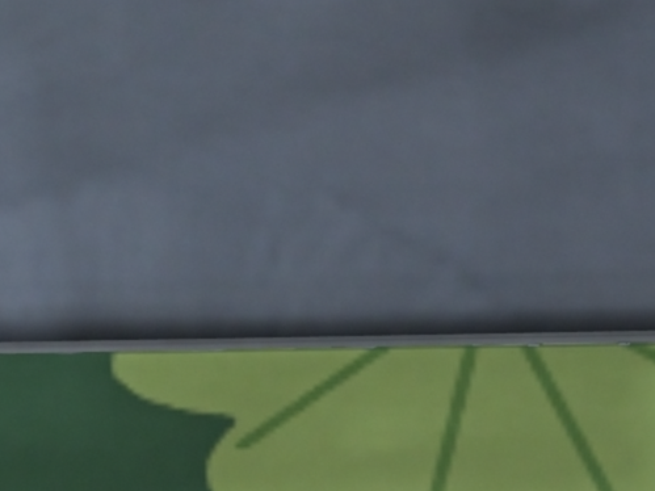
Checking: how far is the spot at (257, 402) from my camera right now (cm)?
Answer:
12.4 cm.
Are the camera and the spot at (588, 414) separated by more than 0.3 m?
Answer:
No.
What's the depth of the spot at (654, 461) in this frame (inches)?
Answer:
4.9 in.
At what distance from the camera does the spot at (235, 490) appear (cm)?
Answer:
12.5 cm.
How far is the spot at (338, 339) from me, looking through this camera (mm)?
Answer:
126 mm.
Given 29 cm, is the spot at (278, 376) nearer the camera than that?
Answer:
Yes.
